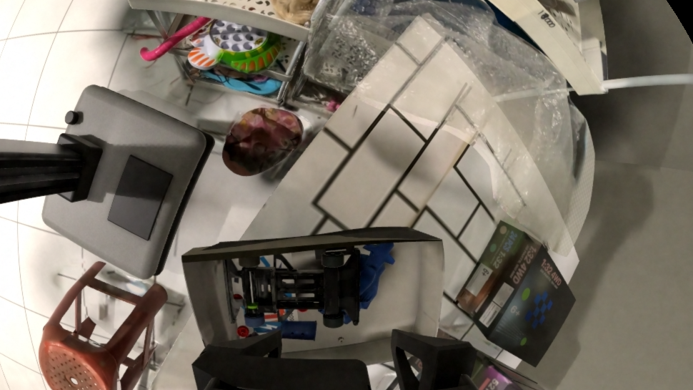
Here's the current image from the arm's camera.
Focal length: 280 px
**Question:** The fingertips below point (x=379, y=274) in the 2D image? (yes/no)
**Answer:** Yes

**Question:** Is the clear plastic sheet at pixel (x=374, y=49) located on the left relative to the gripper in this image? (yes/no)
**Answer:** No

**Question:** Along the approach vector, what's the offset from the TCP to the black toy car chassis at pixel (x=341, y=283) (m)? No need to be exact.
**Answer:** Approximately 0.10 metres

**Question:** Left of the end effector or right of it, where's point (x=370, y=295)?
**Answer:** Right

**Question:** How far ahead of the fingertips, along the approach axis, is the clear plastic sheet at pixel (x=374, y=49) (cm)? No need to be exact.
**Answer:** Approximately 11 centimetres

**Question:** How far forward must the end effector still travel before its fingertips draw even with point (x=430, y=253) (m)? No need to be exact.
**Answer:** Approximately 0.11 metres

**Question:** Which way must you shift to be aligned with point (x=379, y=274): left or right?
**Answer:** Right

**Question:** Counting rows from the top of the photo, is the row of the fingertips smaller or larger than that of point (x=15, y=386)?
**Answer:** Smaller

